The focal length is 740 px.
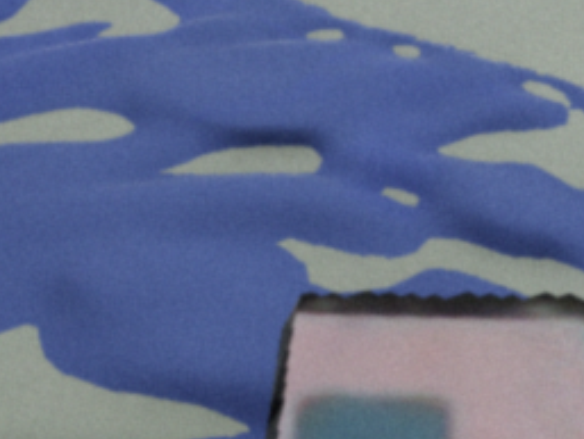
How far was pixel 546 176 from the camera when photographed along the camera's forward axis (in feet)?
1.035

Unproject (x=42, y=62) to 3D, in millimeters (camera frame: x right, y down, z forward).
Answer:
(-124, -77, 413)

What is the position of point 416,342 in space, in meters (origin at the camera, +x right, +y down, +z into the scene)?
(0.027, 0.027, 0.157)

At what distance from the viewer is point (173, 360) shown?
9.77 inches

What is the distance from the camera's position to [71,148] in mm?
356

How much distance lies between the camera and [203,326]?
0.260 metres

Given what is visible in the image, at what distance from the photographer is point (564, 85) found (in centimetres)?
37.1

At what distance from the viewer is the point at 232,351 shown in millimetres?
248

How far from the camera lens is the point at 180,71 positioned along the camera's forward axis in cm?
39.6

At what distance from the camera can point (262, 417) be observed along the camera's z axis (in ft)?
0.758

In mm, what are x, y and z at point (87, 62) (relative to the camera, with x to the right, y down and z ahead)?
(-102, -78, 413)

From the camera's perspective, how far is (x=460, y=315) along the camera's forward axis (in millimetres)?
162
